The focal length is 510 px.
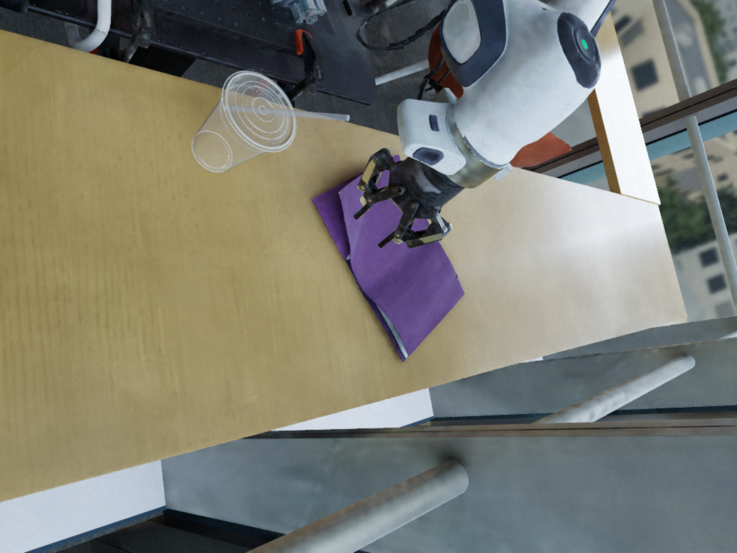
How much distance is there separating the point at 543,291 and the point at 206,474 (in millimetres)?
856

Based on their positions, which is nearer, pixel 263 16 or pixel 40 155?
pixel 40 155

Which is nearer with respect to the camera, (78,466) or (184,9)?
(78,466)

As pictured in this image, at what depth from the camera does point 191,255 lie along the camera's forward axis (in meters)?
0.622

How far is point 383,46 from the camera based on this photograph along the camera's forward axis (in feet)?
7.466

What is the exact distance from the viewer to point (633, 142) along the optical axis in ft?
6.556

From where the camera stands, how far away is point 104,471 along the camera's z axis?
50.6cm

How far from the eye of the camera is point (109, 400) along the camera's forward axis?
1.717 feet

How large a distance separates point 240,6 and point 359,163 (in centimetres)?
29.1

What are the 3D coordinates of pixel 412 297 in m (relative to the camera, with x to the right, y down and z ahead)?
(0.073, 0.034, 0.849)

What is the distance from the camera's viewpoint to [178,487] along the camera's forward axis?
1.155 meters

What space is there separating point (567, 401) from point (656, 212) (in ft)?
3.085

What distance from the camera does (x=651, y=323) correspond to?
5.569 feet

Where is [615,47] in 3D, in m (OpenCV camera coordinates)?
(1.025, -0.950, 2.128)

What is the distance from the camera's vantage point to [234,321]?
2.106 ft

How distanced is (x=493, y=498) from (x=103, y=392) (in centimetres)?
43.4

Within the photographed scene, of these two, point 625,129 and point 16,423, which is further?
point 625,129
